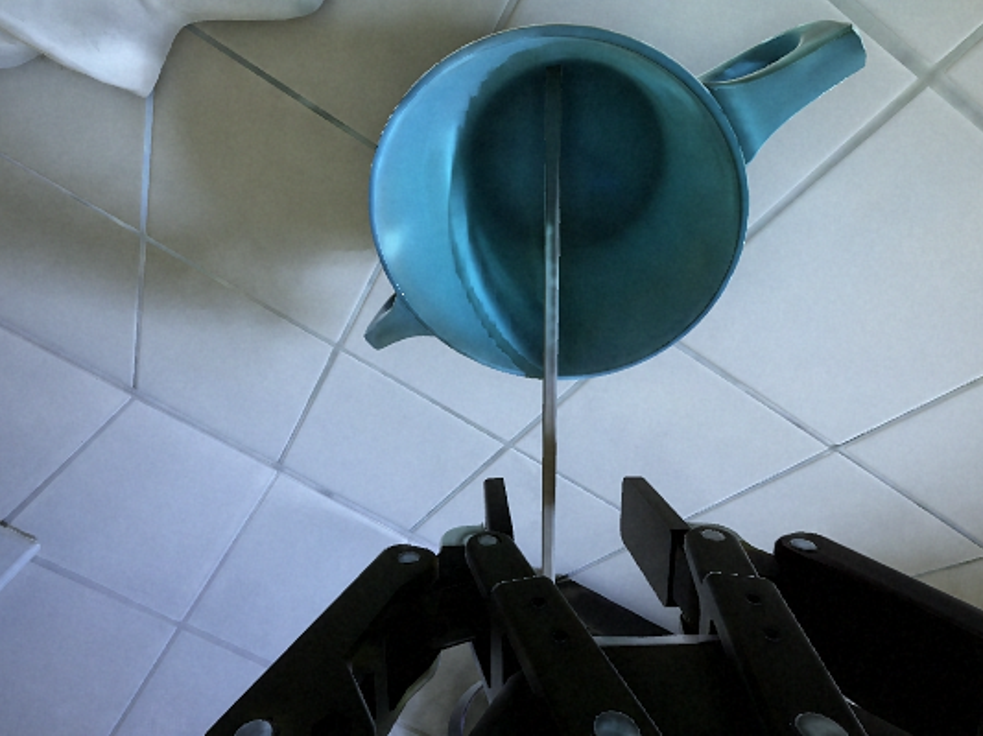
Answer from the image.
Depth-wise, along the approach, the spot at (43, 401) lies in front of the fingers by 16.3 cm.
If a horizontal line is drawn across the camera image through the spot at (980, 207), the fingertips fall below it.
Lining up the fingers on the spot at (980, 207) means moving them 13.2 cm right and 9.5 cm up.
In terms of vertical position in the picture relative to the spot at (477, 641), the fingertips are further up.
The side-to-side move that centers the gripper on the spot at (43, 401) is 30.5 cm left.
